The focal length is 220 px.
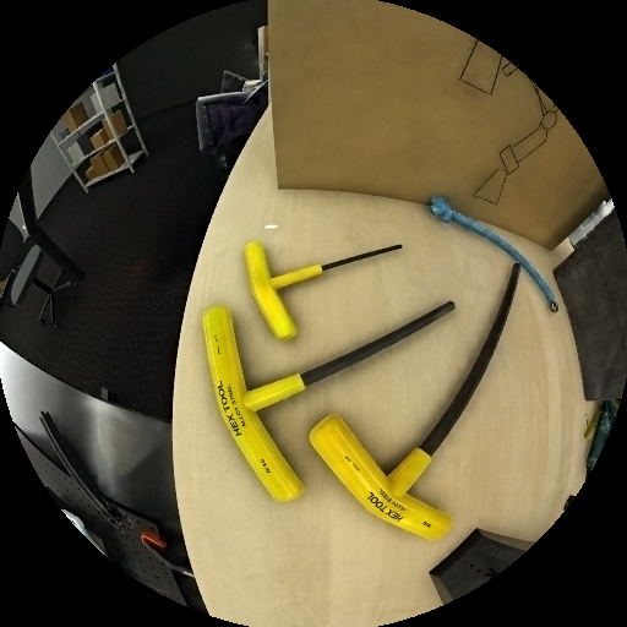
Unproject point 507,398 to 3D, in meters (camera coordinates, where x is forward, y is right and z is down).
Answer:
(0.134, 0.176, 0.077)

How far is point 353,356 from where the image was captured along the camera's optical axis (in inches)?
5.15

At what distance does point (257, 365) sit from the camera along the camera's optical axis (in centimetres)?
13.7

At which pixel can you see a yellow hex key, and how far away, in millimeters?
(282,320), 136 millimeters

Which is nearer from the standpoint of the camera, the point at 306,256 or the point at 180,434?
the point at 180,434

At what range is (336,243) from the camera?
17.8 cm

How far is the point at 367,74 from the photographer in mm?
87

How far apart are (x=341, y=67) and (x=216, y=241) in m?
0.176

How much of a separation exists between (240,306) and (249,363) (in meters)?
0.041

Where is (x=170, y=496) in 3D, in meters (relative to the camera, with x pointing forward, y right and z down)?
(0.174, -0.188, 0.241)

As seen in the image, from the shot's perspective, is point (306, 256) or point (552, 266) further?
point (552, 266)

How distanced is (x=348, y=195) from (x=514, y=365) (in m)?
0.242

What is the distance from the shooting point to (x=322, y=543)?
0.091 meters

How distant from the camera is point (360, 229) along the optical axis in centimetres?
18.6

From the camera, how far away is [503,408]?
0.131m

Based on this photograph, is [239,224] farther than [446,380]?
Yes

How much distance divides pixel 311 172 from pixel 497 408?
276 mm

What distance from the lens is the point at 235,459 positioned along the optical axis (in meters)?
0.112
